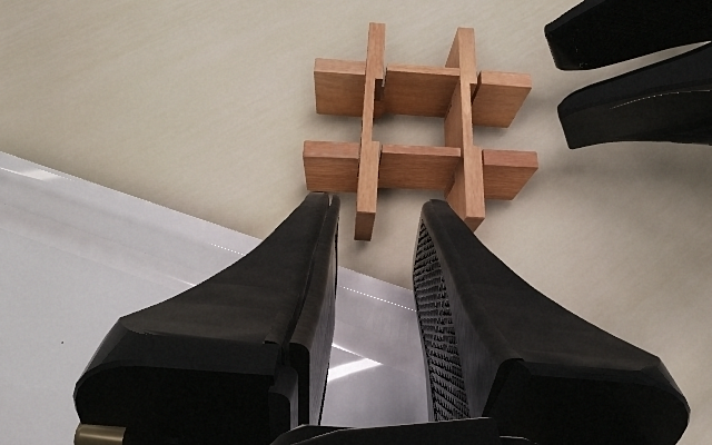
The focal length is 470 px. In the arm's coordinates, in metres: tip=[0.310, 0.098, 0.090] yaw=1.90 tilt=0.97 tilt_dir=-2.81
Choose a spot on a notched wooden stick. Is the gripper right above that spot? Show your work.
Notched wooden stick: at (364, 185)
Where the gripper would land: (366, 268)
Gap right in the picture: about -0.003 m
Gap up in the picture: about 0.019 m
Picture right, in the arm's axes = (cos(yaw), sin(yaw)) = (cos(1.90), sin(1.90)) = (-0.323, 0.946)
Picture up, in the arm's axes = (-sin(yaw), cos(yaw)) = (-0.946, -0.323)
Move = gap right * picture right + gap up * picture up = -0.003 * (-0.323, 0.946) + 0.019 * (-0.946, -0.323) = (-0.017, -0.009) m
Target = tip + move = (0.310, 0.098) + (-0.017, -0.009) = (0.293, 0.089) m
Distance to move = sqrt((-0.017)^2 + (-0.009)^2) = 0.019 m
Lined up (within 0.02 m)? 0.019 < 0.02, so yes
